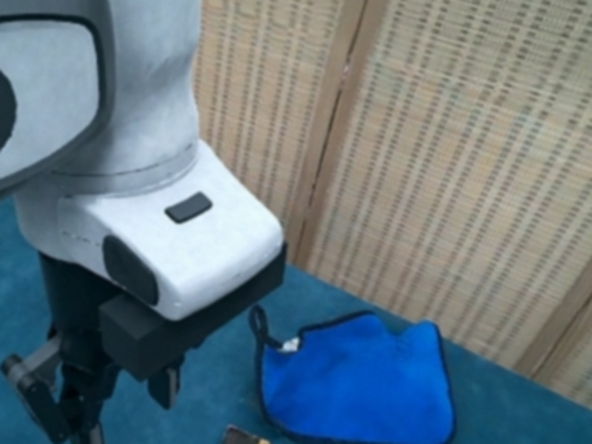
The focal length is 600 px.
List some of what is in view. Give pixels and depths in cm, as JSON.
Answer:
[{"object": "blue cloth", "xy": [379, 368], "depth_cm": 70.5}]

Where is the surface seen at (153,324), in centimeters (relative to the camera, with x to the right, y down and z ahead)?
(-5.6, 4.0, 22.8)

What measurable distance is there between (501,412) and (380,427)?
0.517ft

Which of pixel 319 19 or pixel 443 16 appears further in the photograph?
pixel 319 19

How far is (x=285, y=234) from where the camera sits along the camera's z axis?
1260mm

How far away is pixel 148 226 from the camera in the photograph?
229 millimetres

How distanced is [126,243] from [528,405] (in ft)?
2.145

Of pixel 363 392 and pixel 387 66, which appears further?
pixel 387 66

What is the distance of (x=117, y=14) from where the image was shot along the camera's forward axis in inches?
7.65

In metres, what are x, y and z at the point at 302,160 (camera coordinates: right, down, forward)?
(0.009, -0.117, 1.150)

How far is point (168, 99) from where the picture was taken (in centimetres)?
23.3

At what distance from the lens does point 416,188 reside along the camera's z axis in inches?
42.77

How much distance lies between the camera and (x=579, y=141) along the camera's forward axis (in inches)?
36.97

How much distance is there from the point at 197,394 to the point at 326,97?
0.592 m

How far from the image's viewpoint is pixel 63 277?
0.267 meters

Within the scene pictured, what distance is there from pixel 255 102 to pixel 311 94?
113 millimetres

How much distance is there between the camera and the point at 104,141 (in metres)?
0.220
